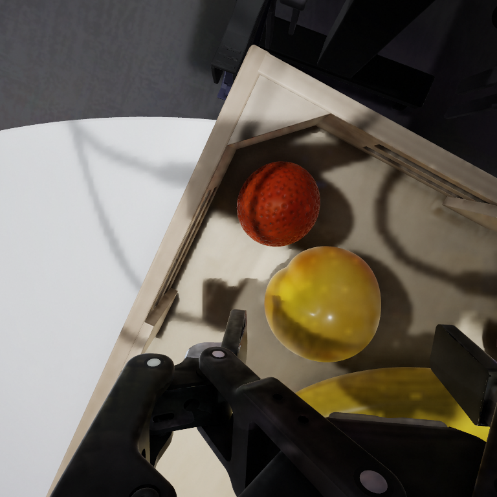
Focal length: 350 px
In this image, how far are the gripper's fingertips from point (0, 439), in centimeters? approximately 26.5cm
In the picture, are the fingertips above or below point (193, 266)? below
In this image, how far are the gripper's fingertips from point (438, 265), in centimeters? approximately 8.8cm
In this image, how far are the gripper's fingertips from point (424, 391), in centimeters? approximately 7.5cm
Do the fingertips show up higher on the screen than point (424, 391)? yes
